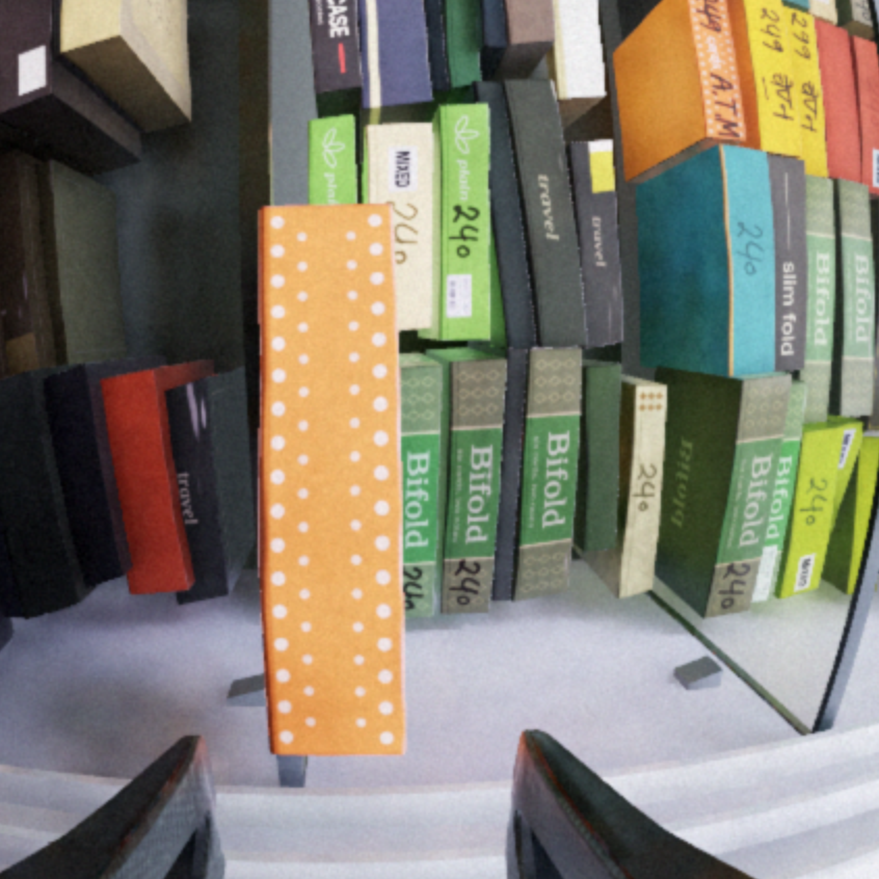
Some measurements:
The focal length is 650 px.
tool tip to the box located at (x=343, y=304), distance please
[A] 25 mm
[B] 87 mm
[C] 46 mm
B
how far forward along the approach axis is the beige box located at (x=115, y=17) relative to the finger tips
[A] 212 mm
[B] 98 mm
A
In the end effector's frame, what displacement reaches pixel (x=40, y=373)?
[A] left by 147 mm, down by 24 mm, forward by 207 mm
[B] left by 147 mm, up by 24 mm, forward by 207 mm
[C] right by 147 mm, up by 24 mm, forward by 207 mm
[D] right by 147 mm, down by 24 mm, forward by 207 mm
B
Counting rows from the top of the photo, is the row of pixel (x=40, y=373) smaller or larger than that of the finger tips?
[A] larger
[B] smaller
B
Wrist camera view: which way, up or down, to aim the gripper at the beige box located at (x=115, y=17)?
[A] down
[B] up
B
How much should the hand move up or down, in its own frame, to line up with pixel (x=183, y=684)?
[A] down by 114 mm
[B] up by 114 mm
A
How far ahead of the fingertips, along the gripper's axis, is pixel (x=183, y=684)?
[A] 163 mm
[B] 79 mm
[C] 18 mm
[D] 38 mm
A
